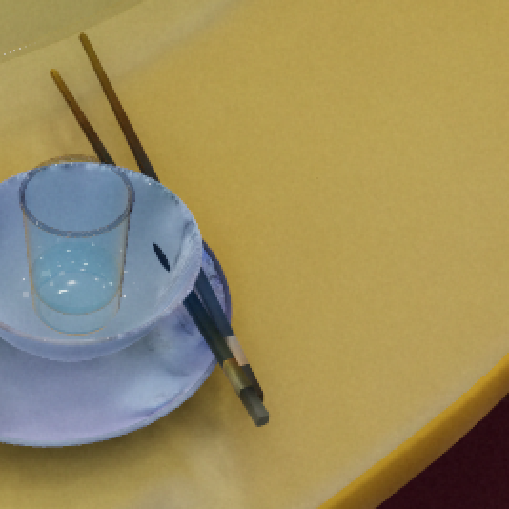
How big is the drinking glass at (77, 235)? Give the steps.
True size ≈ 8.3 cm
Endpoints: (77, 154), (77, 335)
Size in the image = 335 − 154 = 181 px
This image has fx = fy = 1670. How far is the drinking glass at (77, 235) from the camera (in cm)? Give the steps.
Distance = focal length × true size ÷ size in the image = 1670 × 8.3 ÷ 181 = 76.6 cm
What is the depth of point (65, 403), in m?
0.758
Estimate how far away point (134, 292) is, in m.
0.791
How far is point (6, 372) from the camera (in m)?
0.769
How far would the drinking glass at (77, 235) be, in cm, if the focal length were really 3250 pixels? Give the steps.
Distance = focal length × true size ÷ size in the image = 3250 × 8.3 ÷ 181 = 149.0 cm
